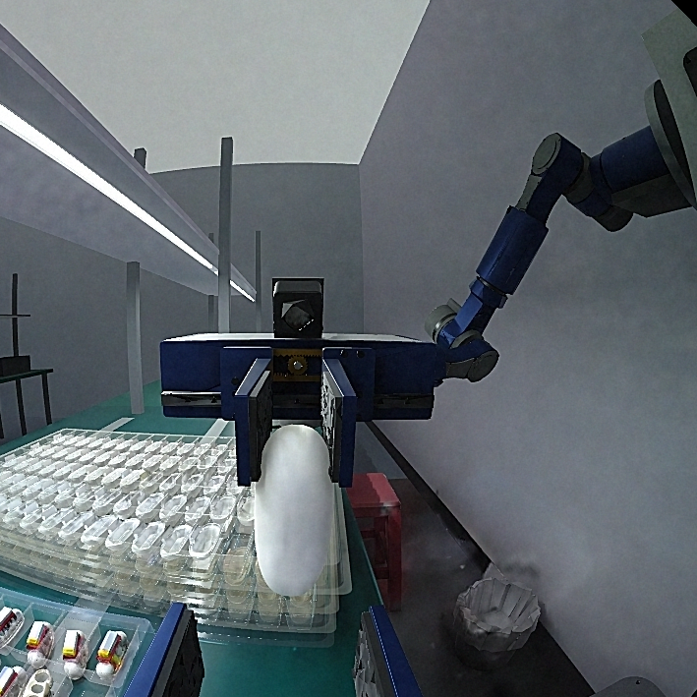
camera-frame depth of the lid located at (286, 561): 3.7 inches
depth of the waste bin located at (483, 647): 31.5 inches
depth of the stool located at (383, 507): 45.8 inches
